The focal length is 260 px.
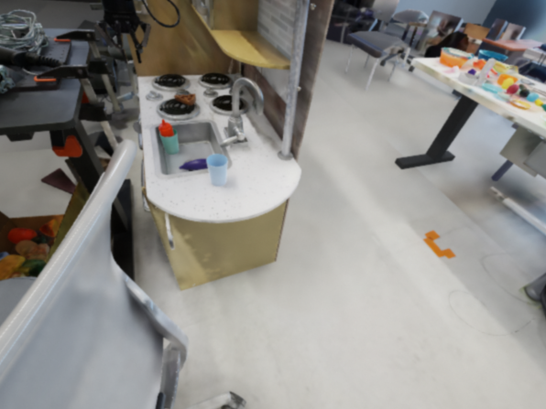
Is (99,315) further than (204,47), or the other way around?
(204,47)

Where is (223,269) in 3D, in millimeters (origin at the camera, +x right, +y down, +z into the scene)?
(-187, 244, 1023)

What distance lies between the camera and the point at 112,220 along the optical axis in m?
1.051

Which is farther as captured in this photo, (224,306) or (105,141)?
(105,141)

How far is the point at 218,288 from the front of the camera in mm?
1043

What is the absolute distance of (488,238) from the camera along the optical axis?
134.8 cm

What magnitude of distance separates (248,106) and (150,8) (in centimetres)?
45.0

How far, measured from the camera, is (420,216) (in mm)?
1408

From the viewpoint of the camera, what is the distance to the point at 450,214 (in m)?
1.440

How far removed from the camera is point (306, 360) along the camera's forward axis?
2.981 feet

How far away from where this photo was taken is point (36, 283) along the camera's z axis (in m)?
0.096

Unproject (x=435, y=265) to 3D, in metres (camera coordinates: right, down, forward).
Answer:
(0.766, 0.282, 1.203)

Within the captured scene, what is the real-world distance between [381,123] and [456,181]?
75.2 cm

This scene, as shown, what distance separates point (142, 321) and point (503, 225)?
5.930 feet

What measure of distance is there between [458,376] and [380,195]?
34.29 inches

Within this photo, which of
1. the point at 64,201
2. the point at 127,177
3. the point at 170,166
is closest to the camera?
the point at 170,166

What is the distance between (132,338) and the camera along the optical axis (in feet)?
1.360
